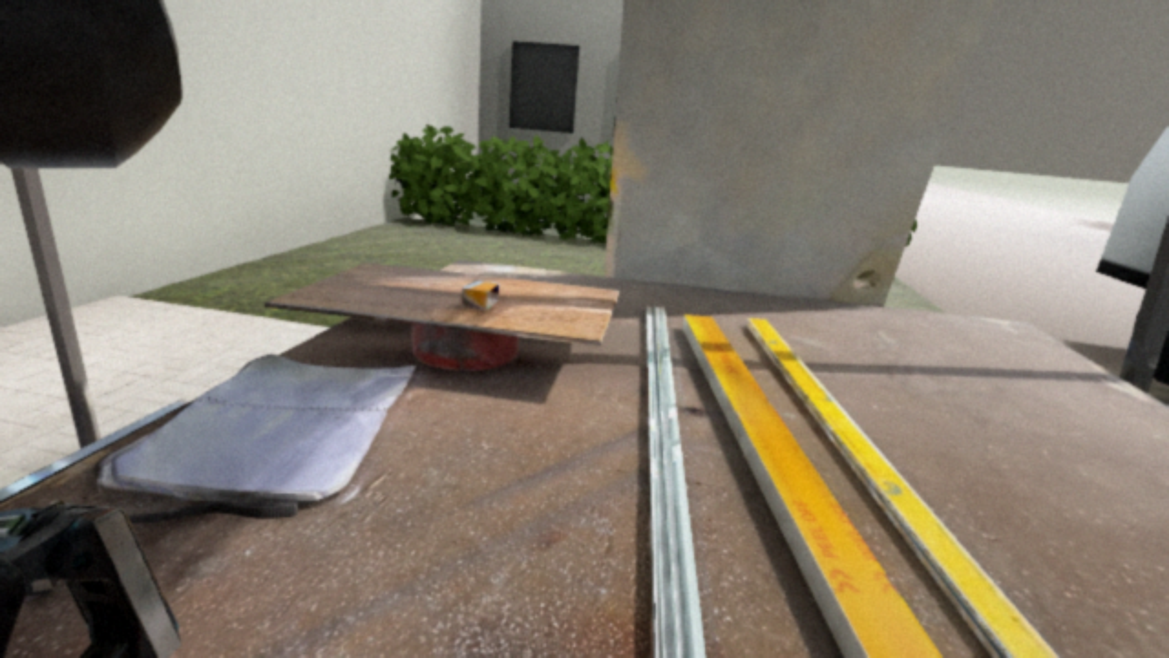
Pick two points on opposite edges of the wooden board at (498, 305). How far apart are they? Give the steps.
Physical span ~ 42.4 cm
Edge pixels: (310, 284), (610, 318)
Apparent span = sqrt((610 - 310)**2 + (318 - 284)**2) = 302 px
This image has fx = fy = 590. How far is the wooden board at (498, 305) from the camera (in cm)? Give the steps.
Depth = focal length * physical span / apparent span = 590 * 42.4 / 302 = 82.8 cm
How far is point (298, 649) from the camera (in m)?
0.370
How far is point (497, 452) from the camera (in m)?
0.606
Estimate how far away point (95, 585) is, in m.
0.207
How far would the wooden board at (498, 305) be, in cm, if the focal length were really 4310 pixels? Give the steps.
Depth = focal length * physical span / apparent span = 4310 * 42.4 / 302 = 605.1 cm
